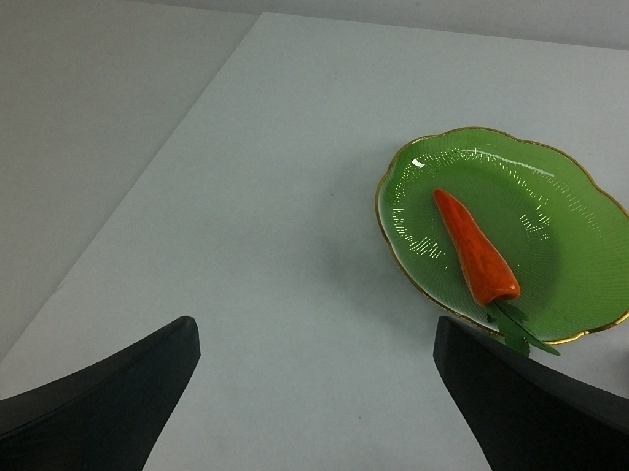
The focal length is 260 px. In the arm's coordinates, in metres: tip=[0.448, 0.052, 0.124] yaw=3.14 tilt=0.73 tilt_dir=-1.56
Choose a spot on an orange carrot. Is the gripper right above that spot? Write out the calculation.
Orange carrot: at (480, 260)
Where the gripper would land: (320, 354)
Offset right in the image: about 0.151 m
Offset up in the image: about 0.079 m
Image right, in the arm's axes = (cos(yaw), sin(yaw)) = (cos(3.14), sin(3.14)) = (-1.000, 0.002)
Image up, in the arm's axes = (-sin(yaw), cos(yaw)) = (-0.002, -1.000)
Move = offset right * image right + offset up * image up = 0.151 * (-1.000, 0.002) + 0.079 * (-0.002, -1.000) = (-0.151, -0.079) m
New position = tip + move = (0.448, 0.052) + (-0.151, -0.079) = (0.297, -0.027) m
Length of the move = sqrt((-0.151)^2 + (-0.079)^2) = 0.170 m
Lined up (within 0.02 m)? 0.170 >= 0.02, so no
